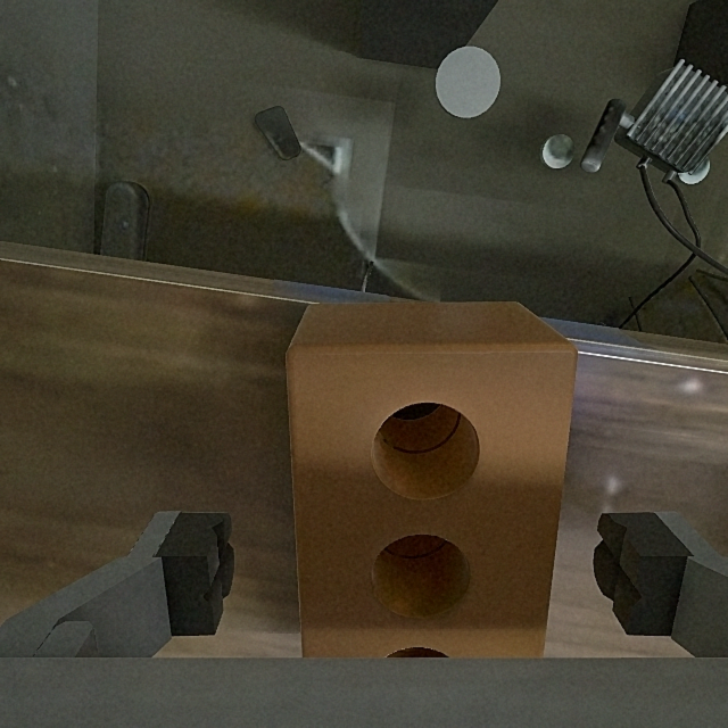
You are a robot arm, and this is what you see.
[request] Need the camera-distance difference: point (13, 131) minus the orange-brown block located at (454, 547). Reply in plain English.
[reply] It's 589 millimeters farther away.
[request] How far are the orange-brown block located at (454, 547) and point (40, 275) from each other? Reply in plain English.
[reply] It comes to 118 millimeters.
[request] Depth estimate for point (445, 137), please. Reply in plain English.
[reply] Point (445, 137) sits about 930 millimeters away.
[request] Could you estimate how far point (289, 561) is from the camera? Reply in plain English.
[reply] Roughly 158 millimeters from the viewpoint.
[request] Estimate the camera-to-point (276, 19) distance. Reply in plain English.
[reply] About 877 millimeters from the camera.
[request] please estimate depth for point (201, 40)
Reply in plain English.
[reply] Around 886 millimeters.
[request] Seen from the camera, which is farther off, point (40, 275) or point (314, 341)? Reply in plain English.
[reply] The farther one is point (40, 275).
